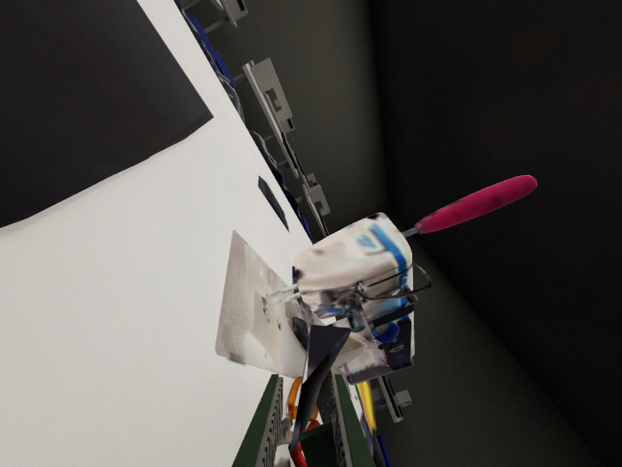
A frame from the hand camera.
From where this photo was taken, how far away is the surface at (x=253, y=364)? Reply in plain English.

About 0.225 meters.

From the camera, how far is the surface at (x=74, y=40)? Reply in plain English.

Maybe 0.160 meters.

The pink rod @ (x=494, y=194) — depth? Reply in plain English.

The pink rod @ (x=494, y=194) sits about 0.267 meters away.

